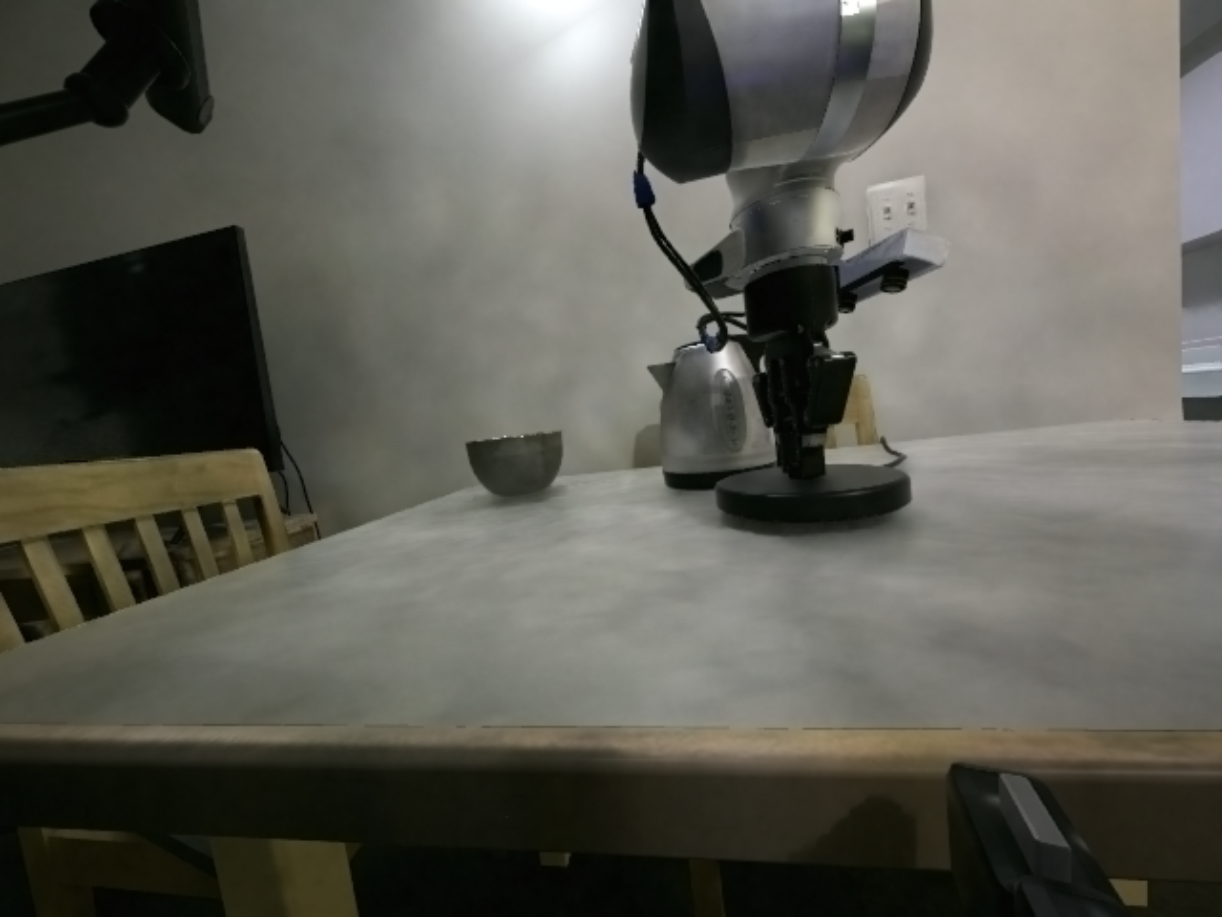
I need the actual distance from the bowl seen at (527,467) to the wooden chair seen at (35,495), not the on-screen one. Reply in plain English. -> About 675 mm apart.
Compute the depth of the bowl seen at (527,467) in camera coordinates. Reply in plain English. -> 656 mm, roughly.
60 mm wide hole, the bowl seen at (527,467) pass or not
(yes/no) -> no
